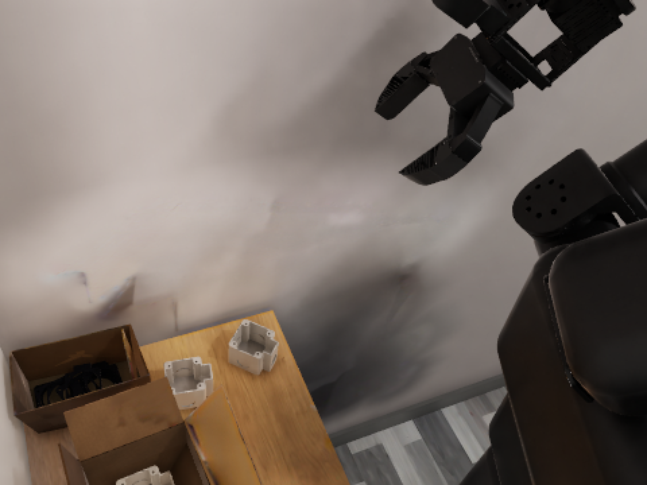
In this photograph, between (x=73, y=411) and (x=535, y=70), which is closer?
(x=535, y=70)

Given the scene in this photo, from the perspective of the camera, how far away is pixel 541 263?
714 millimetres

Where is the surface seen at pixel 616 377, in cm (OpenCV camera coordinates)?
(23.1, 10.7, 50.8)

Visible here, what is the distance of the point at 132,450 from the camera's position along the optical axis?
0.799 m

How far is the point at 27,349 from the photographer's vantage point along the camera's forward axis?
0.880 m

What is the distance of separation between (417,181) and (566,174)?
22.0 centimetres

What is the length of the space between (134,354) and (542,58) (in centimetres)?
70.5

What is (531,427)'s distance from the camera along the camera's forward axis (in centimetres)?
72.7

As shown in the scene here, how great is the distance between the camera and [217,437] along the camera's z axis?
774 mm

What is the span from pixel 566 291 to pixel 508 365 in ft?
0.861

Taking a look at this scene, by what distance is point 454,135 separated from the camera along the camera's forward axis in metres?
0.623

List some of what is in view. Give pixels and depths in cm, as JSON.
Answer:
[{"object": "junction box", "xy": [259, 354], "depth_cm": 97.0}]

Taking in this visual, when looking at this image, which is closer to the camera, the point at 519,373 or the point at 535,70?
the point at 535,70

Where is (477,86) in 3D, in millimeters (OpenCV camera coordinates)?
(144, -146, 598)

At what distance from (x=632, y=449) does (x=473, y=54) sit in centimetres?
38.7

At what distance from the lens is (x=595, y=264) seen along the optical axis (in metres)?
0.549

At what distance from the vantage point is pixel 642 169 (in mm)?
741

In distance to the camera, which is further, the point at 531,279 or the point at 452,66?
the point at 531,279
